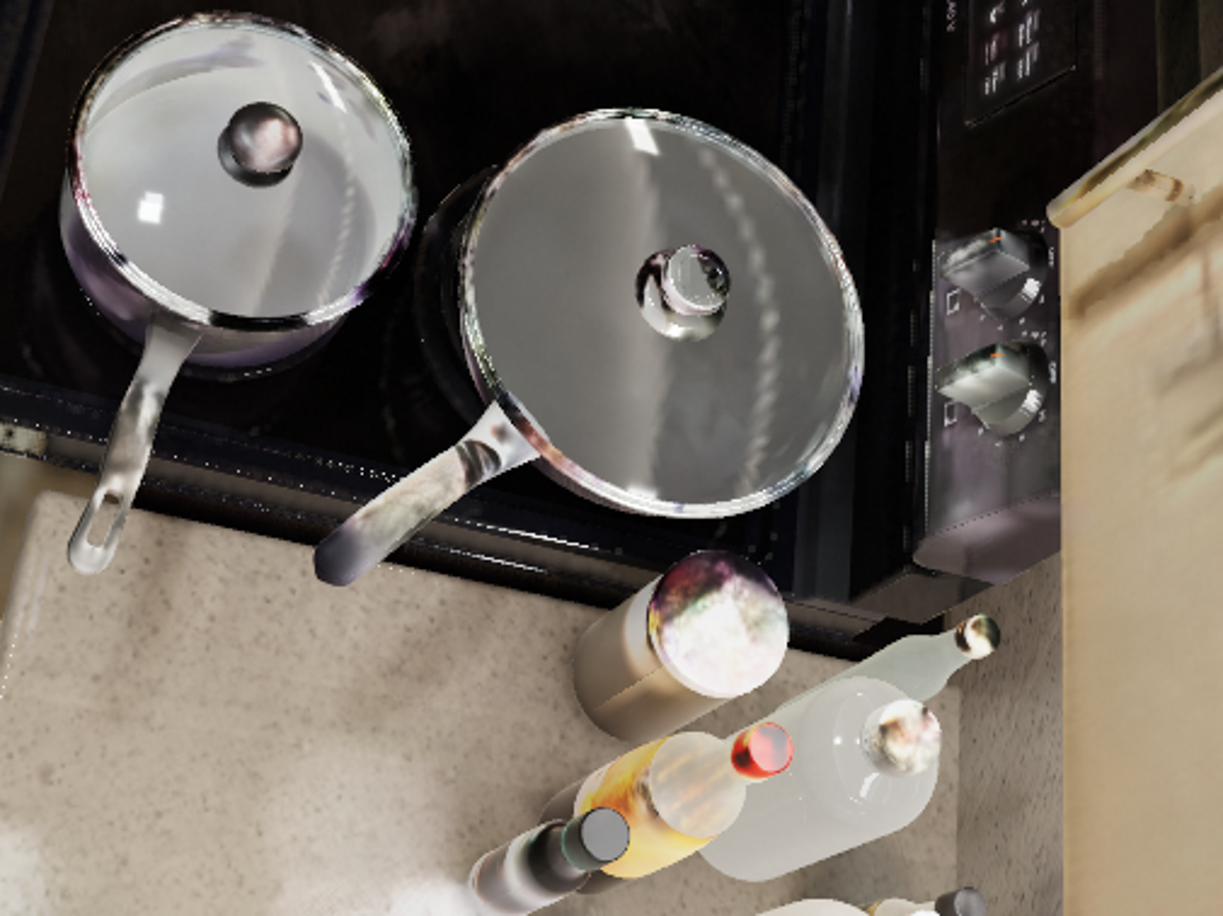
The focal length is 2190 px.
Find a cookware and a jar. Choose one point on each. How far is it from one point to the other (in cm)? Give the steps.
Cookware: pixel (224, 178), depth ≈ 120.3 cm
Jar: pixel (667, 665), depth ≈ 123.2 cm
Gap across the image ≈ 36.5 cm
Depth gap = 123.2 - 120.3 = 2.9 cm
Total distance = √(gap across the image² + depth gap²) = √(36.5² + 2.9²) = 36.6 cm
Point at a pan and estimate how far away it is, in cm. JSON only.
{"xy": [461, 466], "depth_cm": 121.0}
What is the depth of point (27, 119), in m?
1.30
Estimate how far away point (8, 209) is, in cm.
127.2
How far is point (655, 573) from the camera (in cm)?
134.0
